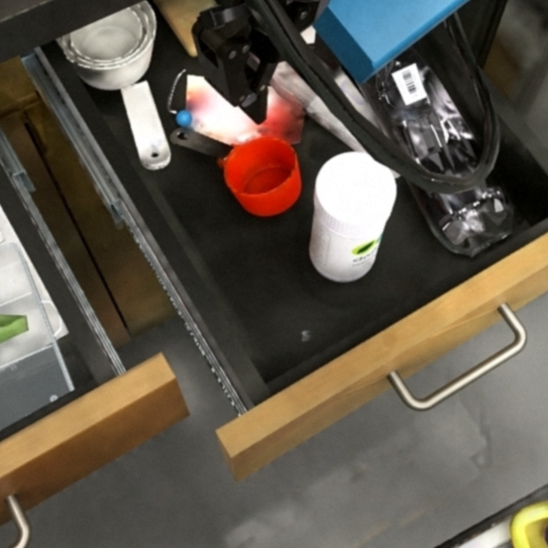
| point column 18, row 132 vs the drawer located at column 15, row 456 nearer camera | The drawer located at column 15, row 456 |
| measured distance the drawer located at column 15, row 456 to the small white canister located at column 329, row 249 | 0.240m |
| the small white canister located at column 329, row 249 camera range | 0.582m |
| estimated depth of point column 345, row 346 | 0.546m |
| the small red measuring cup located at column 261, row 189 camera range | 0.652m |
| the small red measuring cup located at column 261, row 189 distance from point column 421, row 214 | 0.128m |
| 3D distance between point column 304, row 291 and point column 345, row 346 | 0.093m |
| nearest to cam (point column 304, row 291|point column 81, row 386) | Point column 81, row 386 |
